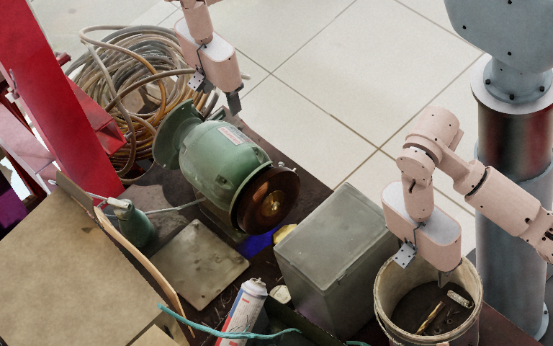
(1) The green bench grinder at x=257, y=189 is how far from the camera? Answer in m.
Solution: 2.00
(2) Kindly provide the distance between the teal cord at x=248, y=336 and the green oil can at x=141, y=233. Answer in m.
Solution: 0.43
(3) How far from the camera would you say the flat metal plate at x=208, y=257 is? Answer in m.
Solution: 2.16
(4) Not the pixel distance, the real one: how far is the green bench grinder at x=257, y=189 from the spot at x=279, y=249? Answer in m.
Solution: 0.17
